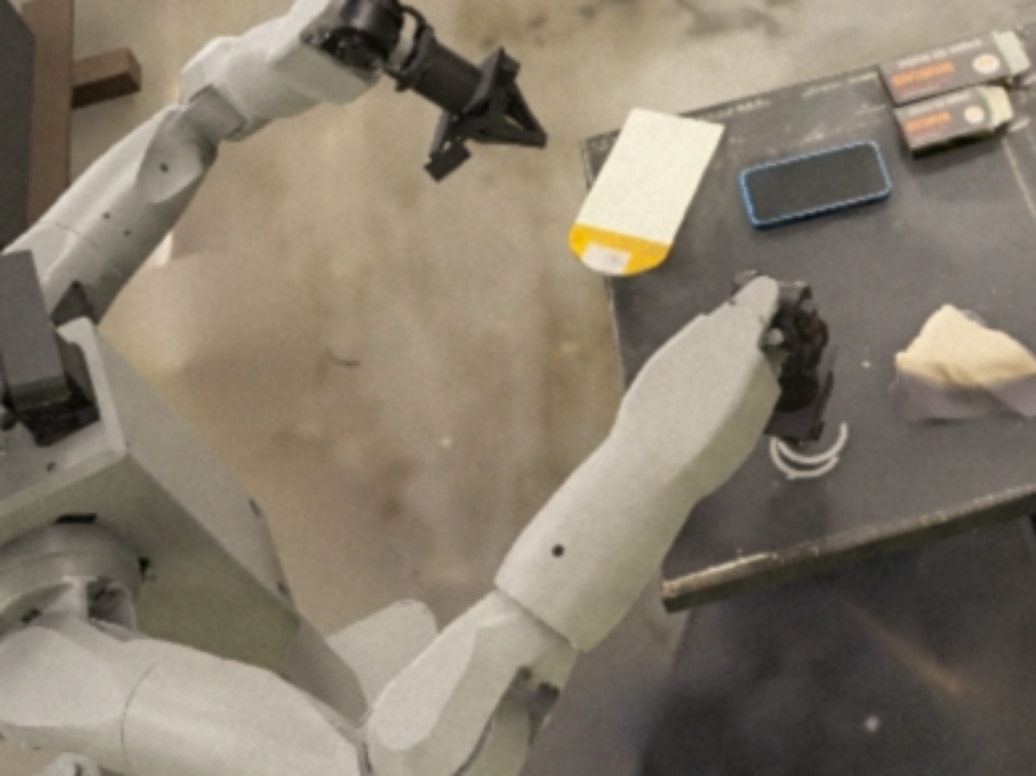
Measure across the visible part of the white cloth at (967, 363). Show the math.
Real span: about 11.3 cm
Endpoints: (965, 310), (971, 418)
Apparent span = sqrt((971 - 965)^2 + (418 - 310)^2) = 108 px
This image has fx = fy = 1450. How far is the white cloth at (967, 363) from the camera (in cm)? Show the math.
Depth = focal length * real span / apparent span = 1450 * 11.3 / 108 = 151.7 cm
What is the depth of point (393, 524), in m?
2.756
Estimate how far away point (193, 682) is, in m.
1.216
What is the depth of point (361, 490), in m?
2.808
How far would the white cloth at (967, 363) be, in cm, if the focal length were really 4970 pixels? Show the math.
Depth = focal length * real span / apparent span = 4970 * 11.3 / 108 = 520.0 cm
